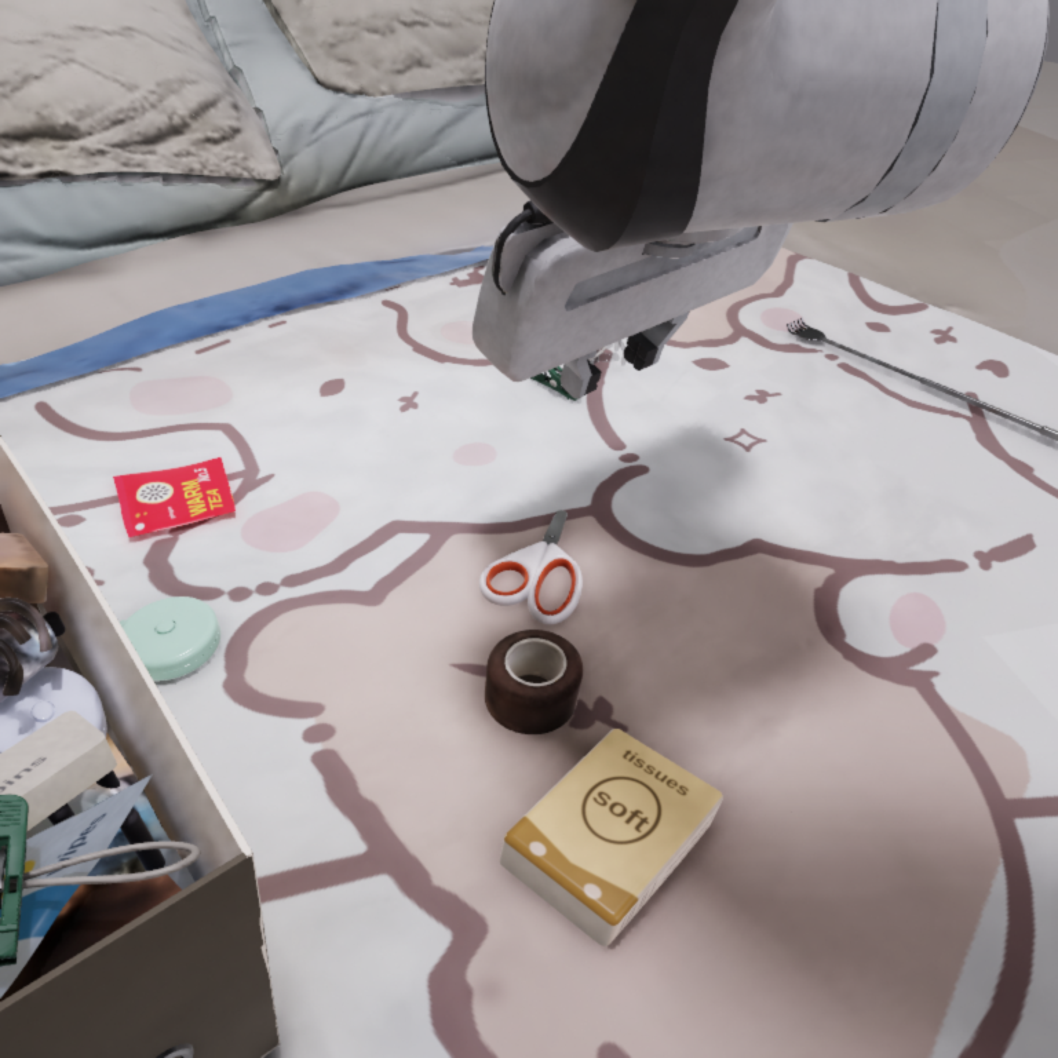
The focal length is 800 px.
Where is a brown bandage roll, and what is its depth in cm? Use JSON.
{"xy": [515, 656], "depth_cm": 39.4}
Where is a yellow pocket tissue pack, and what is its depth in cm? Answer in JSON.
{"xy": [573, 854], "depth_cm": 31.3}
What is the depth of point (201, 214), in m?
0.874
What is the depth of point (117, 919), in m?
0.247
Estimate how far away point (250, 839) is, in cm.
33.9
